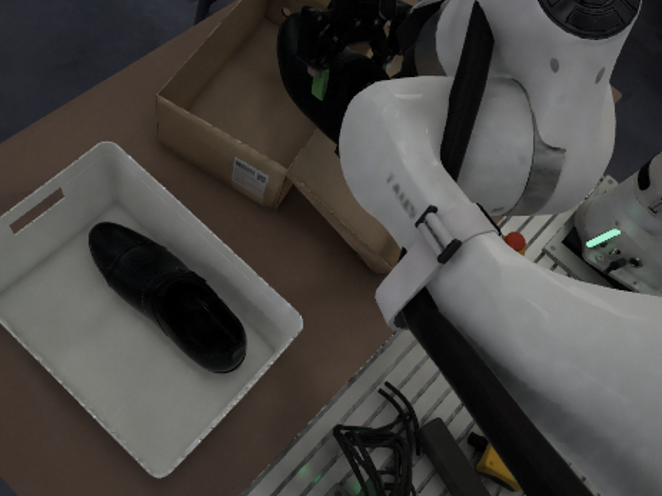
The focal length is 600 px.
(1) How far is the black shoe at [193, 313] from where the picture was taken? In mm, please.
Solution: 772 mm
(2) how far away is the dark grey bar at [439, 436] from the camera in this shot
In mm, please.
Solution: 900 mm
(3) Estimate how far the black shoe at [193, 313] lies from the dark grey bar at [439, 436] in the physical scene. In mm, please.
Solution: 412 mm
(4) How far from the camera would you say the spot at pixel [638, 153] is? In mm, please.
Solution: 2362 mm
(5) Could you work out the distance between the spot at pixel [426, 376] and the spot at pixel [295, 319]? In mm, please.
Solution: 360 mm
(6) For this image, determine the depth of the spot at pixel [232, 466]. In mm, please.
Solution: 741 mm
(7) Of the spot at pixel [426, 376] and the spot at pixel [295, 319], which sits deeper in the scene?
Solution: the spot at pixel [426, 376]
